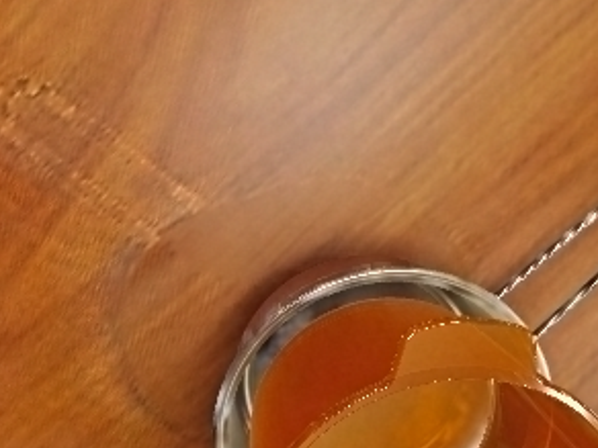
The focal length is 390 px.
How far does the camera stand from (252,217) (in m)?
0.130

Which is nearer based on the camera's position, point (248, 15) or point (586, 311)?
point (248, 15)

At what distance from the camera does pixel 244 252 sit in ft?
0.436

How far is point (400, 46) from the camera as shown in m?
0.122

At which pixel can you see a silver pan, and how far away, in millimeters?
(398, 283), 143 millimeters

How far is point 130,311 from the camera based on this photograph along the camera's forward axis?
5.21 inches

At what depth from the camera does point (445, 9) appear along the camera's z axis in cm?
12.1

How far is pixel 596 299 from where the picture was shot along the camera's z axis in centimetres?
15.9

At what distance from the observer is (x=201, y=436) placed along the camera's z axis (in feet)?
0.492

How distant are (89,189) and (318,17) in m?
0.090

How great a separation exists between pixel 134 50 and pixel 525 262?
0.149 meters

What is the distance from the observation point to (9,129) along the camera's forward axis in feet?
0.360

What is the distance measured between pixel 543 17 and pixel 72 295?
177 mm

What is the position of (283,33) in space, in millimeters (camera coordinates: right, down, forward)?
(-6, -60, 115)

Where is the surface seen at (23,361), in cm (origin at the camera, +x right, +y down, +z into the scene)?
(-9.5, 4.5, 13.1)

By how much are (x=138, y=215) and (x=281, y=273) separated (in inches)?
2.02

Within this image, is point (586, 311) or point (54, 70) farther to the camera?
point (586, 311)
